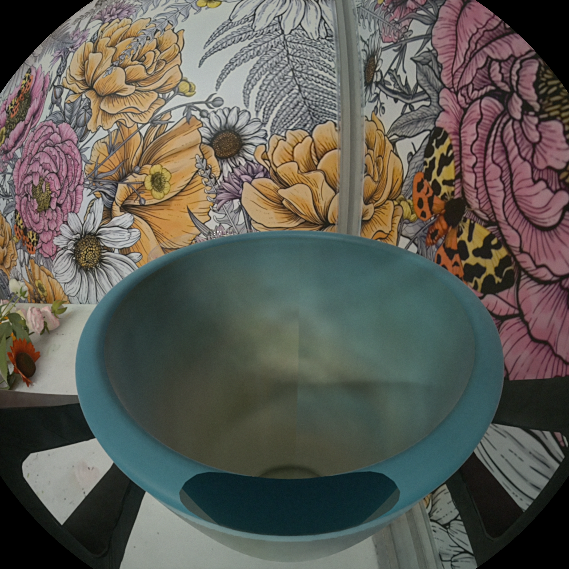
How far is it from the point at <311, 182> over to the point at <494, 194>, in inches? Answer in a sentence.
Measured point to point, the point at <311, 182> and the point at <494, 194> are 12 in apart.

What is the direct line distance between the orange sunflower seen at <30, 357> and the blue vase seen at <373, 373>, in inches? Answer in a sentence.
The straight-line distance between the orange sunflower seen at <30, 357> and the blue vase seen at <373, 373> is 21 in.

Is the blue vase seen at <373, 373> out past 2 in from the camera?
Yes.

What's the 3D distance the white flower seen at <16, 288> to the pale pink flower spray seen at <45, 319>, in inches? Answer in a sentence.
distance from the white flower seen at <16, 288> to the pale pink flower spray seen at <45, 319> is roughly 7 in

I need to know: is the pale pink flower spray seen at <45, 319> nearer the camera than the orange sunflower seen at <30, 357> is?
No.

